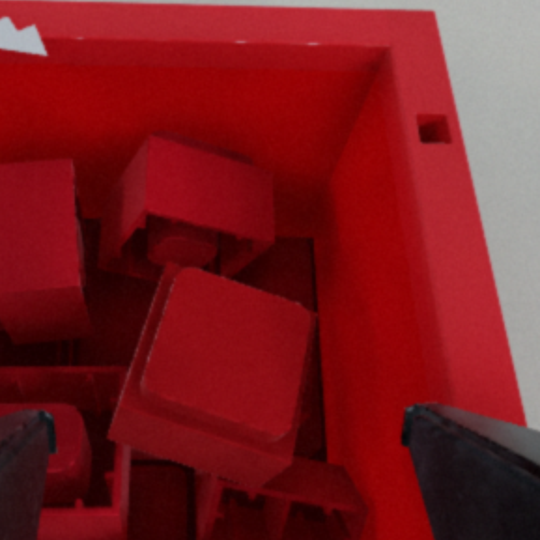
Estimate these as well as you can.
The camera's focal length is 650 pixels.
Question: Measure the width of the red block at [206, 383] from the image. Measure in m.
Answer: 0.030 m

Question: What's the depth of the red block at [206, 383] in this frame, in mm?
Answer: 109 mm

